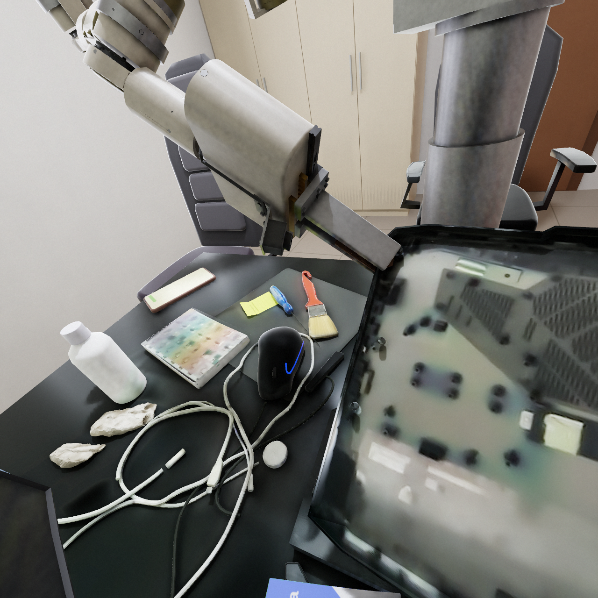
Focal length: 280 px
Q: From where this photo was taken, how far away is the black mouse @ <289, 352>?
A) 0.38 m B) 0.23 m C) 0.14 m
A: A
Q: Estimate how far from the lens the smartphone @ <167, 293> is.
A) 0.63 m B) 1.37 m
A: A
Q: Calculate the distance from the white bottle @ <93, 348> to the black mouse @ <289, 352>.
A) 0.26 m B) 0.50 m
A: A
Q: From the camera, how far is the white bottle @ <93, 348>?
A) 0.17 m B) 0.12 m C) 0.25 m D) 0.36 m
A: D
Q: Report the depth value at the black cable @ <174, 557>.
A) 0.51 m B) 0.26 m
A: B
